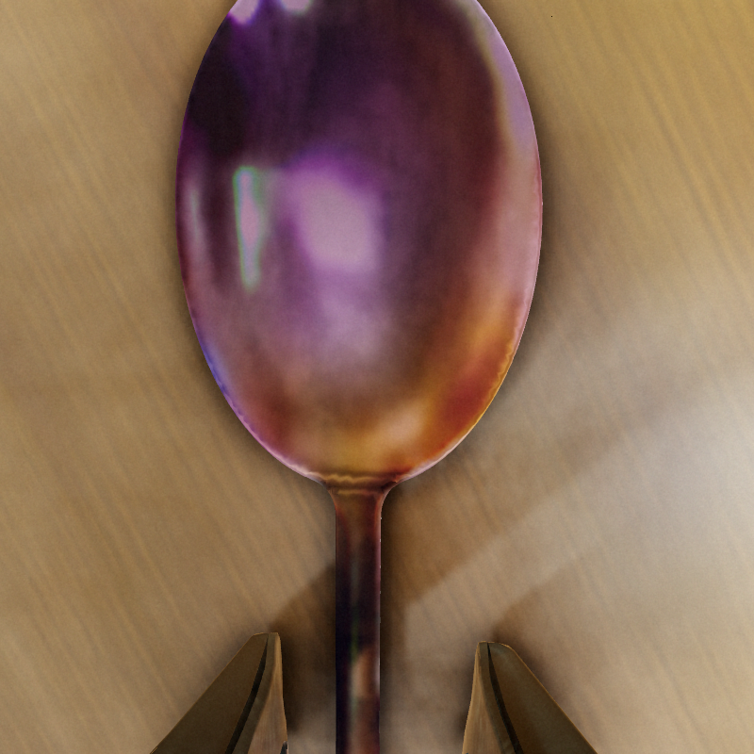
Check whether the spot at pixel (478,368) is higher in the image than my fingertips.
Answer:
Yes
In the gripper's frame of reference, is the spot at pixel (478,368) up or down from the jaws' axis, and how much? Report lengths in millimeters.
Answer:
Up by 38 mm
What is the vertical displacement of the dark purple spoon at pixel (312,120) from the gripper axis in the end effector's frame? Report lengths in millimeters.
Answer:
Up by 64 mm
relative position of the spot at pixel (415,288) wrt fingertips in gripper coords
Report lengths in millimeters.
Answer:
Right by 4 mm, up by 46 mm and forward by 14 mm
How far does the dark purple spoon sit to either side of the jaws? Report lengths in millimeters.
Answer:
Left by 7 mm
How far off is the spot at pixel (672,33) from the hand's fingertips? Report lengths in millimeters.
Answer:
83 mm
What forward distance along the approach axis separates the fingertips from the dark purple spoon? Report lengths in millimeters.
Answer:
13 mm
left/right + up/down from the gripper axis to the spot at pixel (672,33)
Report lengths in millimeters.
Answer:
Right by 32 mm and up by 72 mm
